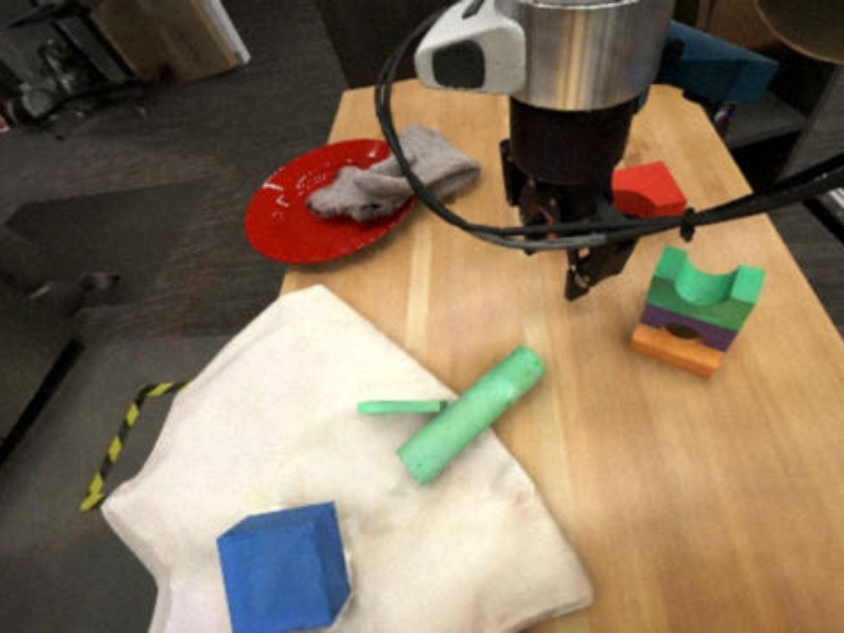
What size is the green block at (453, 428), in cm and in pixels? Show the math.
True size ≈ 14.8 cm
Edge pixels: (408, 469), (535, 354)
Size in the image = √((535 − 408)² + (469 − 354)²) = 171 px
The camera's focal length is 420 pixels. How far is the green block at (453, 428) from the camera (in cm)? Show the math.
Distance from the camera = focal length × true size ÷ size in the image = 420 × 14.8 ÷ 171 = 36.4 cm
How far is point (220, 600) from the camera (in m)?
0.334
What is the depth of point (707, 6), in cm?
93.2
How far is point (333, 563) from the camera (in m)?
0.306
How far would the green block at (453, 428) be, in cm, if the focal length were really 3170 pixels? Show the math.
Distance from the camera = focal length × true size ÷ size in the image = 3170 × 14.8 ÷ 171 = 274.4 cm
